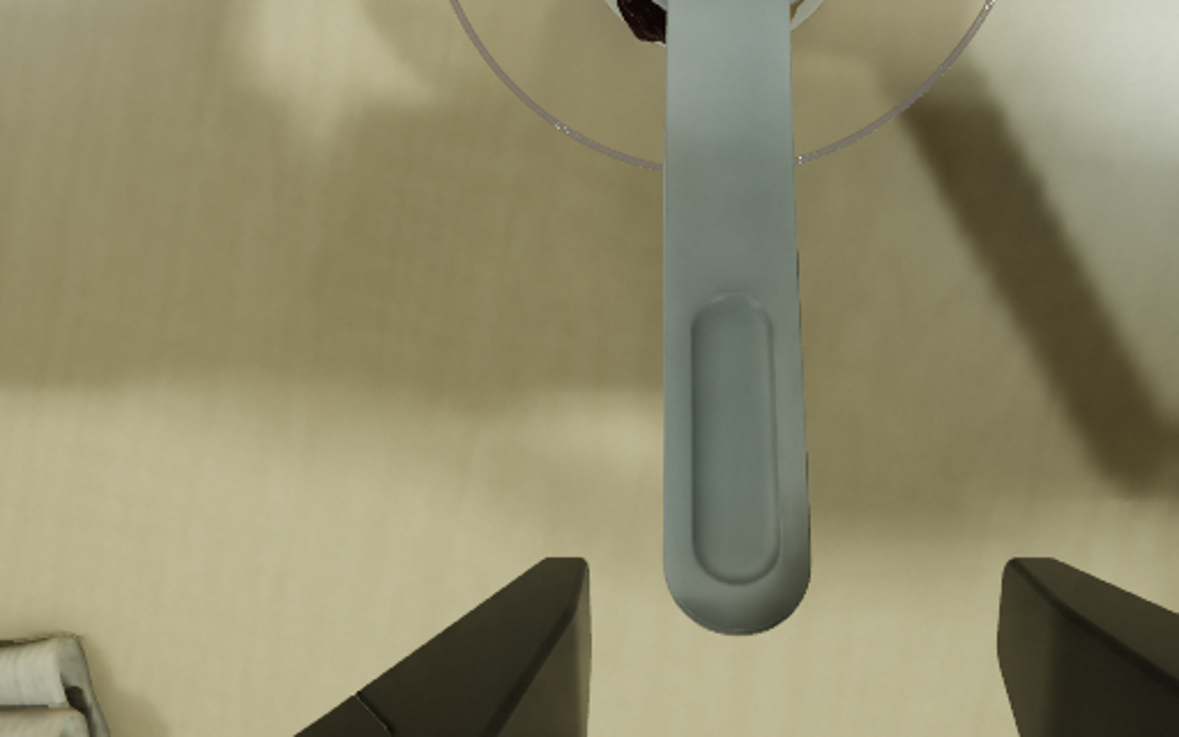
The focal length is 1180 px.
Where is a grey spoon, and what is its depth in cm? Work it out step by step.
Position in the image: (740, 514)
Endpoints: (663, 318), (801, 316)
Apparent size = sqrt((801 - 663)**2 + (318 - 316)**2) = 138 px
True size ~ 1.9 cm
Distance from the camera = focal length * true size / apparent size = 1180 * 1.9 / 138 = 16.2 cm
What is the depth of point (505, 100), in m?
0.249
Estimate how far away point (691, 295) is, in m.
0.166
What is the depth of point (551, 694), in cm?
8.5
